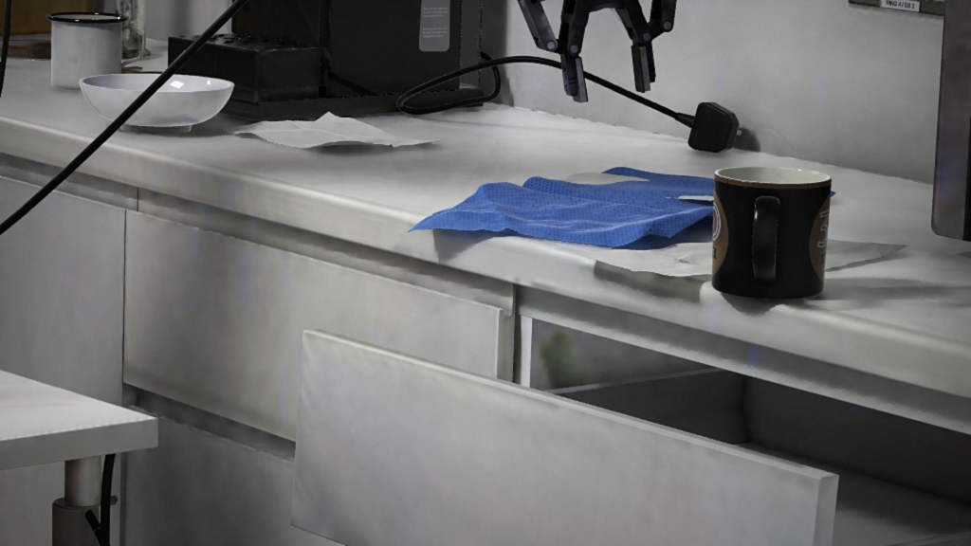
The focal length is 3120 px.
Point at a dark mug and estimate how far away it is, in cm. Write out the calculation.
Location: (789, 219)
Edge pixels: (713, 231), (827, 234)
Size in the image = sqrt((827 - 713)^2 + (234 - 231)^2) = 114 px
Physical size: about 8.8 cm
Distance = focal length * physical size / size in the image = 3120 * 8.8 / 114 = 240.8 cm
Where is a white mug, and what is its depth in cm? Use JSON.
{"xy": [99, 49], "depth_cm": 353.4}
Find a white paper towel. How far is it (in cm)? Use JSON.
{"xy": [644, 261], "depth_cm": 252.6}
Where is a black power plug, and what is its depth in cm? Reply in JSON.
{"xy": [712, 133], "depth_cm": 320.3}
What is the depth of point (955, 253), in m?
2.636
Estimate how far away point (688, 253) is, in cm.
257.9
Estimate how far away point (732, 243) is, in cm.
239.0
